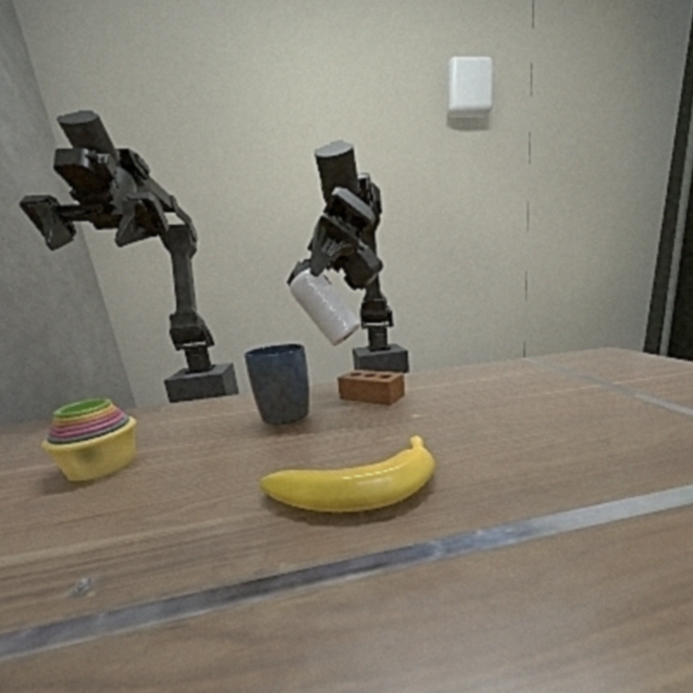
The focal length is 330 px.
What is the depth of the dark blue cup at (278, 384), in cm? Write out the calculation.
True size ≈ 7.7 cm
Opposite edges: (252, 389), (309, 380)
Apparent size = √((309 - 252)² + (389 - 380)²) = 58 px
Distance = focal length · true size / apparent size = 330 · 7.7 / 58 = 43.8 cm
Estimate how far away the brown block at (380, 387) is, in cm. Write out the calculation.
True size ≈ 10.8 cm
Opposite edges: (339, 385), (404, 389)
Apparent size = √((404 - 339)² + (389 - 385)²) = 65 px
Distance = focal length · true size / apparent size = 330 · 10.8 / 65 = 54.8 cm
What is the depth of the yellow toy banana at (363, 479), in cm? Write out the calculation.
True size ≈ 13.7 cm
Opposite edges: (283, 501), (435, 461)
Apparent size = √((435 - 283)² + (501 - 461)²) = 157 px
Distance = focal length · true size / apparent size = 330 · 13.7 / 157 = 28.8 cm
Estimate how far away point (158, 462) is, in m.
0.40
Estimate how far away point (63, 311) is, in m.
1.11
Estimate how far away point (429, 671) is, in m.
0.16
